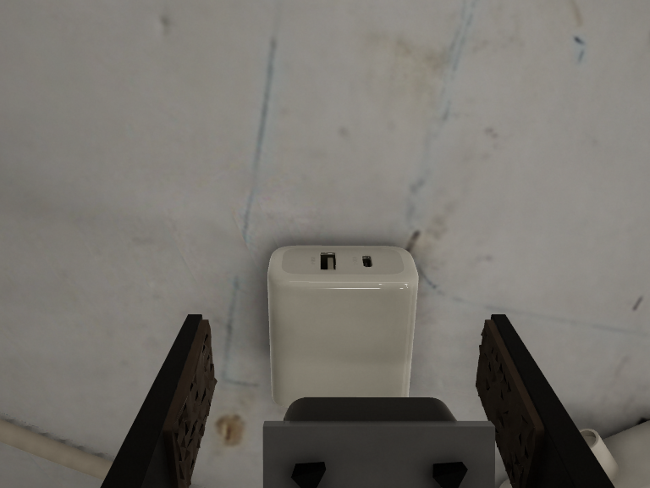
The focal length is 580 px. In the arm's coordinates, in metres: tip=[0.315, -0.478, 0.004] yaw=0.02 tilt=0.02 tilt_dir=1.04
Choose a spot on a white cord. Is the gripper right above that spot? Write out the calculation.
White cord: pixel (73, 454)
Where the gripper would land: (344, 334)
Offset right in the image ≈ -0.106 m
Offset up in the image ≈ -0.071 m
Image right, in the arm's axes = (cos(yaw), sin(yaw)) = (cos(0.02), sin(0.02)) = (1.000, 0.020)
Image up, in the arm's axes = (-sin(yaw), cos(yaw)) = (-0.020, 1.000)
Move = offset right * image right + offset up * image up = -0.106 * (1.000, 0.020) + (-0.071) * (-0.020, 1.000) = (-0.105, -0.073) m
New position = tip + move = (0.315, -0.478) + (-0.105, -0.073) = (0.210, -0.551) m
Length of the move = sqrt((-0.105)^2 + (-0.073)^2) = 0.128 m
Lined up (within 0.02 m)? 0.128 >= 0.02, so no
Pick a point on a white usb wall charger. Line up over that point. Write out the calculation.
White usb wall charger: pixel (371, 306)
Where the gripper would land: (344, 334)
Offset right in the image ≈ 0.008 m
Offset up in the image ≈ 0.010 m
Image right, in the arm's axes = (cos(yaw), sin(yaw)) = (cos(0.02), sin(0.02)) = (1.000, 0.020)
Image up, in the arm's axes = (-sin(yaw), cos(yaw)) = (-0.020, 1.000)
Move = offset right * image right + offset up * image up = 0.008 * (1.000, 0.020) + 0.010 * (-0.020, 1.000) = (0.008, 0.010) m
New position = tip + move = (0.315, -0.478) + (0.008, 0.010) = (0.323, -0.468) m
Length of the move = sqrt(0.008^2 + 0.010^2) = 0.013 m
Already lined up (within 0.02 m)? 0.013 < 0.02, so yes
